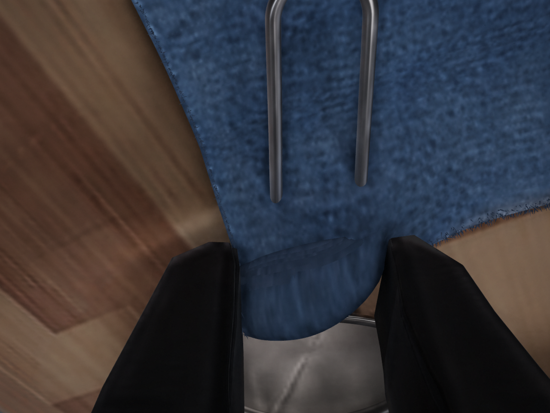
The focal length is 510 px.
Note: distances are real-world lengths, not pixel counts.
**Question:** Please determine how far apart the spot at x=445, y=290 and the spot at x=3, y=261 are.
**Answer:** 4.9 inches.

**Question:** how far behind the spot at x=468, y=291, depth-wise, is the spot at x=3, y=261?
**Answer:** 2.6 inches.

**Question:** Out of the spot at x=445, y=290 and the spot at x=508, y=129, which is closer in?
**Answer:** The spot at x=445, y=290.

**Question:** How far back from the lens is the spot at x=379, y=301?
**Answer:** 3.9 inches.

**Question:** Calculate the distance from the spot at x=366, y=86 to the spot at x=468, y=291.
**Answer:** 1.5 inches.

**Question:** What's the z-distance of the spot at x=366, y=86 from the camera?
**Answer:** 3.3 inches.

